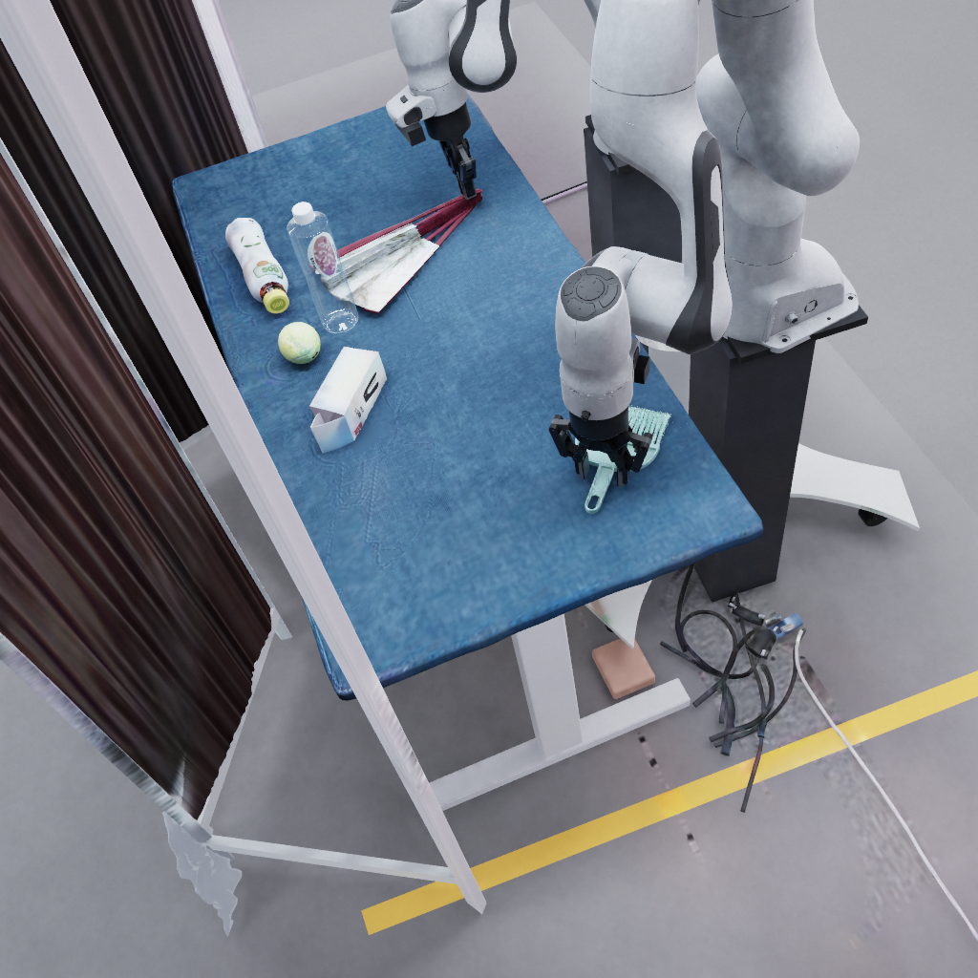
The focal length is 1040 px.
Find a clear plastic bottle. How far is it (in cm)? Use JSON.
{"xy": [325, 284], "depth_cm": 160.7}
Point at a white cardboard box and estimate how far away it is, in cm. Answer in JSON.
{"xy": [350, 376], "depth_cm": 154.9}
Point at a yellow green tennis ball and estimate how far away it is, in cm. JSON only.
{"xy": [306, 348], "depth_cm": 162.1}
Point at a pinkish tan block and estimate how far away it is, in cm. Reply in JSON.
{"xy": [617, 669], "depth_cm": 203.1}
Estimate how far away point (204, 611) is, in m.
1.81
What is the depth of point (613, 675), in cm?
202.5
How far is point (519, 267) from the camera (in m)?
1.73
